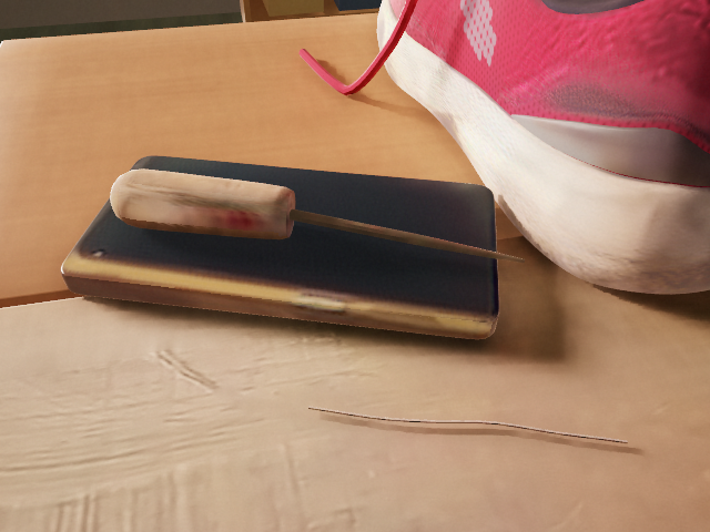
Tell me which of the red shoelace located at (398,33) and the awl located at (239,214) is more distant from the lens. Reply in plain English.
The red shoelace sits farther back.
Next, the distance between the red shoelace located at (398,33) and the awl located at (239,214). Reply in plain English.
I'd say 13.2 cm.
how far away is the spot at pixel (638,19) from the camera in this shot
Reply in plain English.
Close to 18.2 cm.
Say the depth of the spot at pixel (648,144). Reply in plain English.
Approximately 19.1 cm.
Distance, the spot at pixel (673,162) to the spot at pixel (632,74)? Reply in plain English.
Around 3.1 cm, point to point.
